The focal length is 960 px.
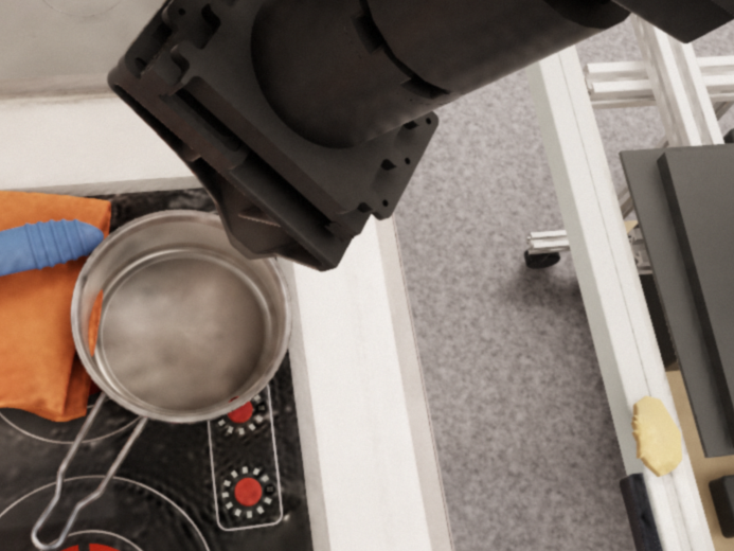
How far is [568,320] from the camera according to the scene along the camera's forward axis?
3.911 ft

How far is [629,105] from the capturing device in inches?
22.73

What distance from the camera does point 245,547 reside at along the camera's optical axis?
41.2cm

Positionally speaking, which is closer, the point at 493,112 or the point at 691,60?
the point at 691,60

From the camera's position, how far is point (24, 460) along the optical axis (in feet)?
1.35

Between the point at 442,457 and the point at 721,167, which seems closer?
the point at 721,167

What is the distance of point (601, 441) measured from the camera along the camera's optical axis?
114.1 cm

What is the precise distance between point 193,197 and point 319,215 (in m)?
0.15

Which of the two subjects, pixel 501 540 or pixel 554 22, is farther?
pixel 501 540

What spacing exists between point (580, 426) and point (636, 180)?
68.1cm

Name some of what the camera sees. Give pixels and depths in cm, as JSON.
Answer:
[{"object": "silver saucepan", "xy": [156, 278], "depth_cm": 45.0}]

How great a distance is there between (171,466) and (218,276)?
0.09m

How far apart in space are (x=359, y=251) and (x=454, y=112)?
32.90 inches

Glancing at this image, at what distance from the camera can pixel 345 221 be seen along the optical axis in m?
0.32

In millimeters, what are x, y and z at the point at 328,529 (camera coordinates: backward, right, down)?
(-425, -17, 111)

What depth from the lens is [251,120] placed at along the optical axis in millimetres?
293

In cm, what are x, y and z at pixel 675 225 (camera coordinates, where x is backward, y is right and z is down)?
(-50.3, 15.7, -2.6)

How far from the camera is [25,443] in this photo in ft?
1.36
